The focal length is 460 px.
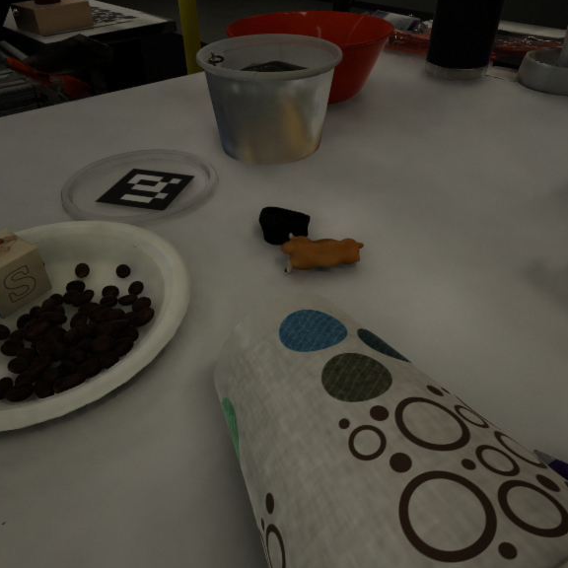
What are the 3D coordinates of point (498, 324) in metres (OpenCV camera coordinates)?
(0.110, 0.021, 0.242)

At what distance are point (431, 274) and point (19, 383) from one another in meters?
0.22

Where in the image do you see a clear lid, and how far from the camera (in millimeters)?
(160, 183), 356 millimeters

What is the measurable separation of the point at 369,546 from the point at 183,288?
165 mm

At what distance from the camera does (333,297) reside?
0.848 feet

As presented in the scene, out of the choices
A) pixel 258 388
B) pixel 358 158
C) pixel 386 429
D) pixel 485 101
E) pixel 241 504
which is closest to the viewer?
pixel 386 429

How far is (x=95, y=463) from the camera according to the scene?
18.5 cm

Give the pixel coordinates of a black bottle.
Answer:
(472, 38)

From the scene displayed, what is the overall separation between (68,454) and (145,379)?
0.143 feet

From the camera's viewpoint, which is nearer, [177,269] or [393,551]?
[393,551]

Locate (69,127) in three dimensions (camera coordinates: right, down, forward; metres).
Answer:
(-0.212, -0.155, 0.451)

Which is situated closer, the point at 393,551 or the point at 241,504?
the point at 393,551

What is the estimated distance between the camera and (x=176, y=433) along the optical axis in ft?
0.64

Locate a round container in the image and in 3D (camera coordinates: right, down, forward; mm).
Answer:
(285,110), at (1, -130, 345)

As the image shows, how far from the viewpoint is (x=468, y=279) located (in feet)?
0.88

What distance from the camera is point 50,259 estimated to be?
280mm

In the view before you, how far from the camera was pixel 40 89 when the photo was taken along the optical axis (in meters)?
0.57

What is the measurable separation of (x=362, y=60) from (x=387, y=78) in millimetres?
123

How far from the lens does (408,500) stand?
0.333 feet

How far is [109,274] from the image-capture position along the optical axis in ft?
0.89
